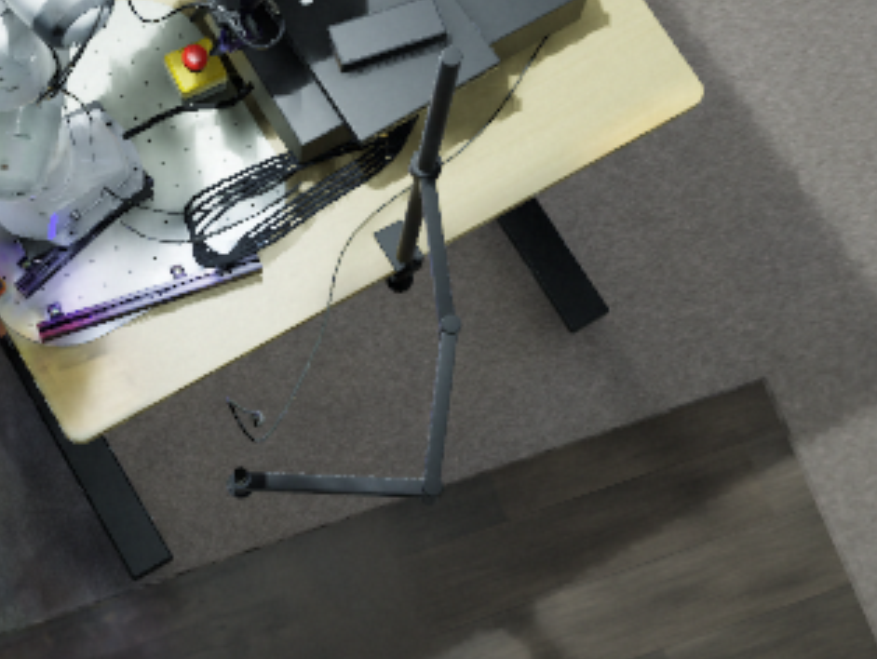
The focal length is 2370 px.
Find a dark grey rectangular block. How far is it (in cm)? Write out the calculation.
Location: (423, 12)
Edge pixels: (332, 50), (440, 16)
Size in pixels = sqrt((440 - 332)^2 + (50 - 16)^2) = 113 px
Physical size ≈ 16.1 cm
Distance = focal length * physical size / size in pixels = 2370 * 16.1 / 113 = 337.7 cm
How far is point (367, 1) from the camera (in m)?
3.392
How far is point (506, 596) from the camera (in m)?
4.305
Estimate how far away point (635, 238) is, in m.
4.536
